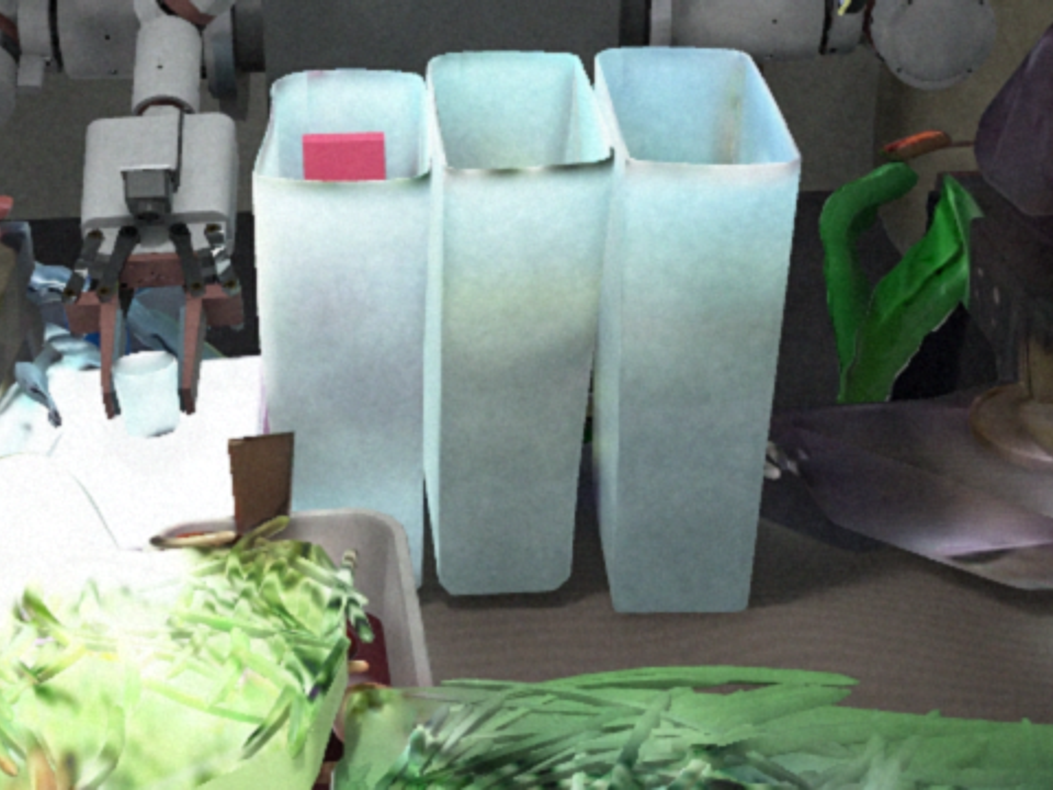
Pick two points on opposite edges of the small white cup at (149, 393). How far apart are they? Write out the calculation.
Actual size ≈ 3.0 cm
Edges: (118, 400), (177, 388)
Apparent size = √((177 - 118)² + (400 - 388)²) = 60 px
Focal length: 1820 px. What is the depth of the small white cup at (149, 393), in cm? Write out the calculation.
Distance from the camera = focal length · actual size / apparent size = 1820 · 3.0 / 60 = 91.0 cm
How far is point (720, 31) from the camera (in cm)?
140.7
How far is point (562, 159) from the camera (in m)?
0.964
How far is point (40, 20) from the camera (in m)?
1.410
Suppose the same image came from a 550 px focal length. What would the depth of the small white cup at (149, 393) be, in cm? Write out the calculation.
Distance from the camera = focal length · actual size / apparent size = 550 · 3.0 / 60 = 27.5 cm
